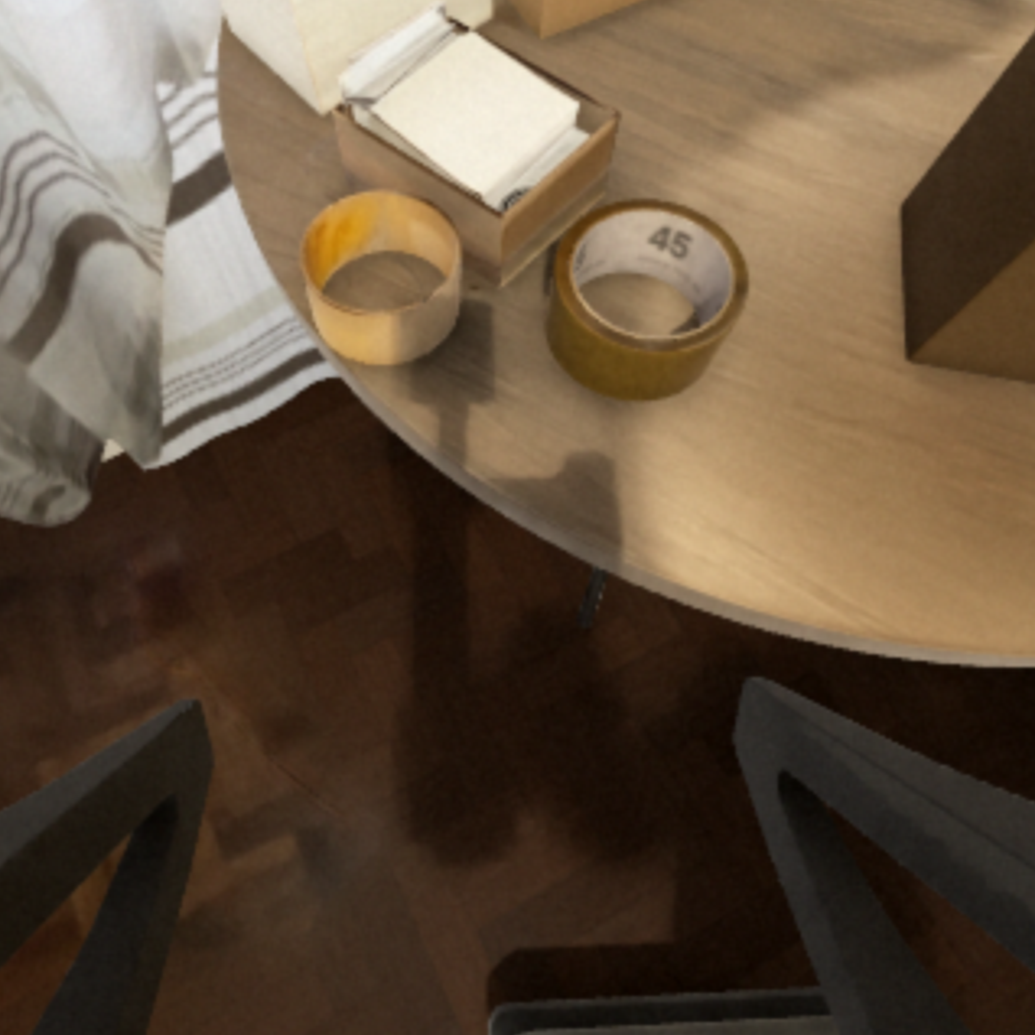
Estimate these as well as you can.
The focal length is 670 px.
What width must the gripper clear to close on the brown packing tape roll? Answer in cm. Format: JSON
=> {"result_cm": 9.0}
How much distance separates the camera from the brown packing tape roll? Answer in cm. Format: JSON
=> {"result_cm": 32.9}
